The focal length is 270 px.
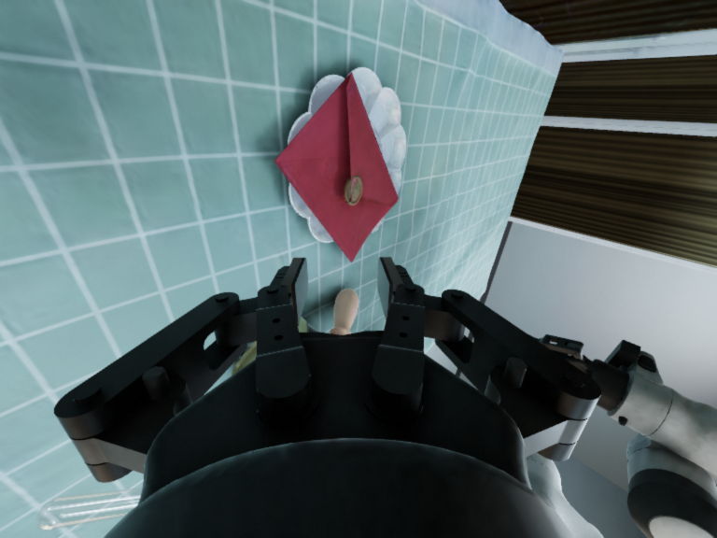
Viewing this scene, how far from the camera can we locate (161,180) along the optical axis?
19.0cm

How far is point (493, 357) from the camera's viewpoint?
0.090 metres

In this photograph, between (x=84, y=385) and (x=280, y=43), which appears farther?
(x=280, y=43)

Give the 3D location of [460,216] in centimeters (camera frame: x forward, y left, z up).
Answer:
(60.0, -22.3, 11.5)

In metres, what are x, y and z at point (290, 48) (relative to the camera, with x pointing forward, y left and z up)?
(0.218, 0.054, 0.175)

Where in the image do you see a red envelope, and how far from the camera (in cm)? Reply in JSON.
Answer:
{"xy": [330, 148], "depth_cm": 26.1}

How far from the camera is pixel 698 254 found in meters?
1.095

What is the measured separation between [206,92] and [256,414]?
0.707ft

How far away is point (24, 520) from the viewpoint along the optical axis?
0.207m

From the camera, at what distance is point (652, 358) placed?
18.77 inches

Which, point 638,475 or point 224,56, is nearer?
point 224,56

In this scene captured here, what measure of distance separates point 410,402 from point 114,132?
0.715 feet

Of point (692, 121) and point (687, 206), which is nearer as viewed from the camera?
point (692, 121)

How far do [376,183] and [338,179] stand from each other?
6.0 centimetres

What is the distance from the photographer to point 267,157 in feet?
0.780

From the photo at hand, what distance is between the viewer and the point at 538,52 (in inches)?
22.29

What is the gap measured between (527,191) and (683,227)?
573 mm

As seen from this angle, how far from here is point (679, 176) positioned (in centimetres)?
101.6

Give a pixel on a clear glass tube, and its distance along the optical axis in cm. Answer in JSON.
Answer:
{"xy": [114, 502], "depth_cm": 23.6}

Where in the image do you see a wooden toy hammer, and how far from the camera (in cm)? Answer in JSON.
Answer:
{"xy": [346, 318], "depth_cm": 34.4}
